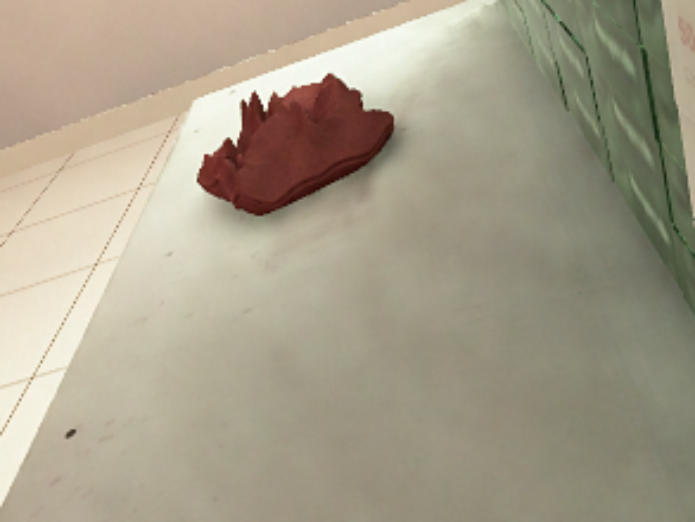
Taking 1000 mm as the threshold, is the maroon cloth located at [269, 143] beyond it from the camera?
no
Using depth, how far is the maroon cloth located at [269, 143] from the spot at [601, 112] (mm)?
about 200 mm
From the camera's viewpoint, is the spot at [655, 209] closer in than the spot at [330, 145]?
yes
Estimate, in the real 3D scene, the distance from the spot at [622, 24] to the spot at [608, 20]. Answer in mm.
about 17 mm
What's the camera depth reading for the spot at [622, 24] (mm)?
about 215 mm
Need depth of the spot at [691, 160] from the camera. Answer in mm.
about 123 mm
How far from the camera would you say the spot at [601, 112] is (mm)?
about 292 mm
